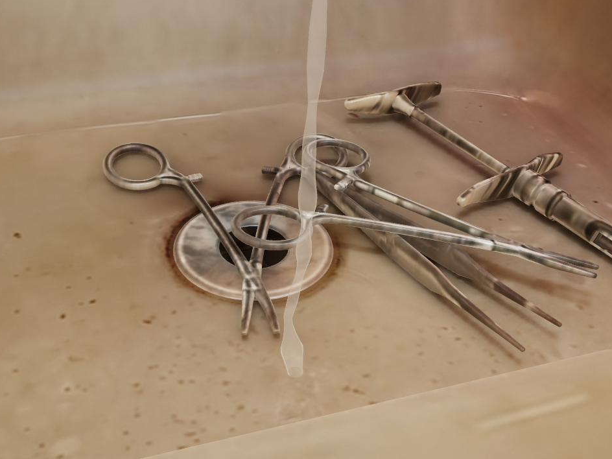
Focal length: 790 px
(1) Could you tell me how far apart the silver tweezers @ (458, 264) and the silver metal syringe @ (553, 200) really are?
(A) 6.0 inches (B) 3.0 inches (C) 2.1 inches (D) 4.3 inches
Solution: C
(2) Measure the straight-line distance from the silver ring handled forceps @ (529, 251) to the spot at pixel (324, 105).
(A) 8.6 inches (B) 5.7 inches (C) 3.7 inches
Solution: B
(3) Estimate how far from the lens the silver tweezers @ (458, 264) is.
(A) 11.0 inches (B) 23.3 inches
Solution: A
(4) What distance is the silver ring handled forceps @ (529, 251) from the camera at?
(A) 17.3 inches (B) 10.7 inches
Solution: B
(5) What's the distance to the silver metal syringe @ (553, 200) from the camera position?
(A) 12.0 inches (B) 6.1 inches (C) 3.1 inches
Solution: A
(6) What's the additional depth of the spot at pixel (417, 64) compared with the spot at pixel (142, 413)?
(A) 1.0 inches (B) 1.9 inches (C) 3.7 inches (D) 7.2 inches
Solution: D
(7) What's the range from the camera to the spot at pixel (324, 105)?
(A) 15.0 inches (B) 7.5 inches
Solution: A
